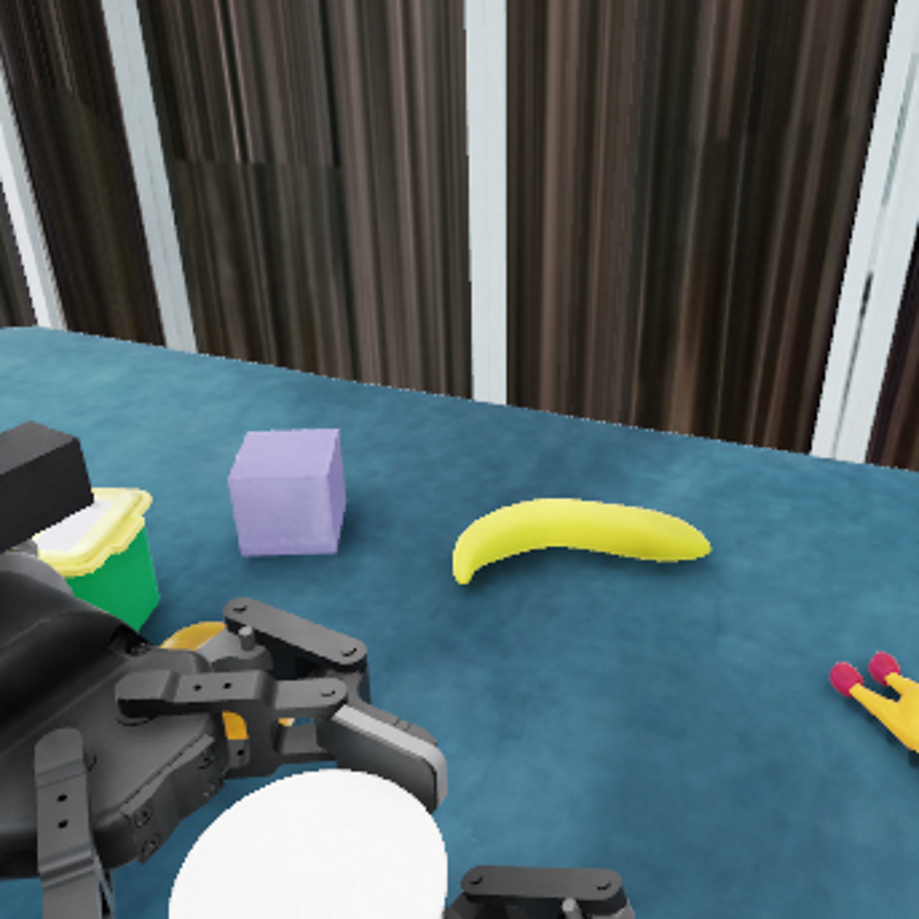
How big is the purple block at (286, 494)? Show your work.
True size ≈ 9.3 cm
Edges: (285, 431), (288, 554)
Apparent size = √((288 − 285)² + (554 − 431)²) = 123 px
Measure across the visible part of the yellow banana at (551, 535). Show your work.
True size ≈ 16.2 cm
Edges: (456, 546), (682, 522)
Apparent size = √((682 − 456)² + (546 − 522)²) = 227 px
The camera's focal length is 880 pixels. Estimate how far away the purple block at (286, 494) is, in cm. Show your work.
Distance = focal length × true size ÷ apparent size = 880 × 9.3 ÷ 123 = 66.5 cm
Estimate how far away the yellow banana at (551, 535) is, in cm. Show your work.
Distance = focal length × true size ÷ apparent size = 880 × 16.2 ÷ 227 = 62.8 cm
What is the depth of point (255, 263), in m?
1.449
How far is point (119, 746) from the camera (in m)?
0.259
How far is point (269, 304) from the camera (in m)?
1.471
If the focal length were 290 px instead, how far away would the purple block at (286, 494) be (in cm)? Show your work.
Distance = focal length × true size ÷ apparent size = 290 × 9.3 ÷ 123 = 21.9 cm
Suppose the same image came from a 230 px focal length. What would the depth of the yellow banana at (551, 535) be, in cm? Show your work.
Distance = focal length × true size ÷ apparent size = 230 × 16.2 ÷ 227 = 16.4 cm
